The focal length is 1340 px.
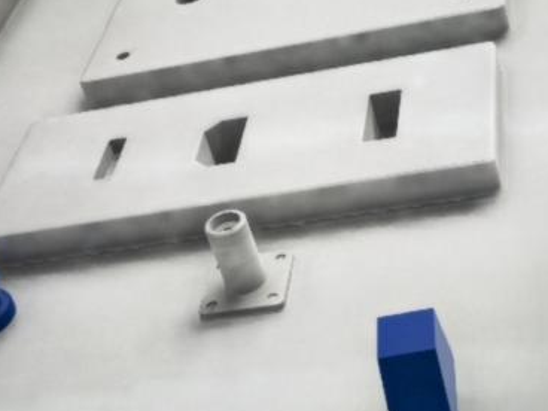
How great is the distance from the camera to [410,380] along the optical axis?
20.0 cm

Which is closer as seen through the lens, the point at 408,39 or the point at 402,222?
the point at 402,222

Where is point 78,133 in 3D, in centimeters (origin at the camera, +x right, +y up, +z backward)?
(-4.7, 1.7, -32.4)

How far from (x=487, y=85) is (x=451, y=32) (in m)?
0.037

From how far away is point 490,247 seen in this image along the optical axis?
0.842ft

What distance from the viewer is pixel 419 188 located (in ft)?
0.891

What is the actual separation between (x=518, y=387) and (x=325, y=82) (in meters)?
0.109

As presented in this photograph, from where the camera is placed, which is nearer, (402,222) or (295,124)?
(402,222)

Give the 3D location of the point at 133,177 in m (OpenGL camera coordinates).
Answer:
(-0.031, 0.006, -0.299)

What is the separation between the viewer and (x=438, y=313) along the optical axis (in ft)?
0.804

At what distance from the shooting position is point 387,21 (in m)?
0.327

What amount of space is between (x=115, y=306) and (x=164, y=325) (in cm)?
1.5

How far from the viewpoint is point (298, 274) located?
0.267m

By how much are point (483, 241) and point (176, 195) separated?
69 mm

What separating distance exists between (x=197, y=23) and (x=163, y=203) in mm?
84

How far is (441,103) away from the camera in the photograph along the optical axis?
0.947 ft

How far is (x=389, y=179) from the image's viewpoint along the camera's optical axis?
0.272m

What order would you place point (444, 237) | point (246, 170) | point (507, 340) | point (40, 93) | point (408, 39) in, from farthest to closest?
point (40, 93) > point (408, 39) > point (246, 170) > point (444, 237) > point (507, 340)

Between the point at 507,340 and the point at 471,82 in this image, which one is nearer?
the point at 507,340

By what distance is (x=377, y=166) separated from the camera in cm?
27.6

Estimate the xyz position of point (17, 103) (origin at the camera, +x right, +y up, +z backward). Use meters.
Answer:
(-0.070, 0.028, -0.365)

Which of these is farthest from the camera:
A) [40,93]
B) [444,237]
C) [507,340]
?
[40,93]

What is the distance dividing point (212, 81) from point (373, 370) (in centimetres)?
12.4
